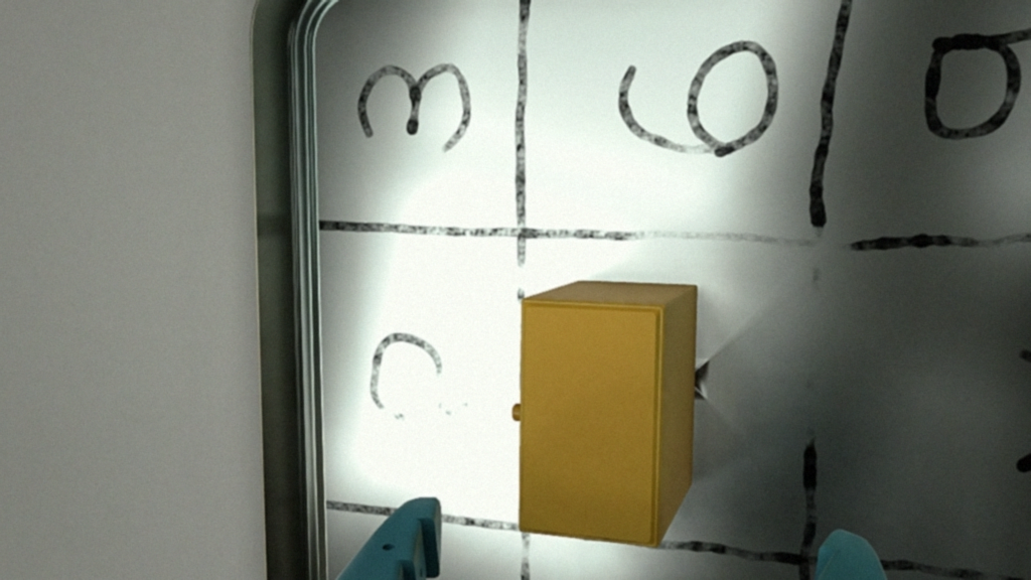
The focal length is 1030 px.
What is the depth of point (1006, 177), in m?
0.182
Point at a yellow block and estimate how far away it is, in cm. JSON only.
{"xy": [632, 417], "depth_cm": 16.5}
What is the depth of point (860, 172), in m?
0.189
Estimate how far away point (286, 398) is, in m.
0.225
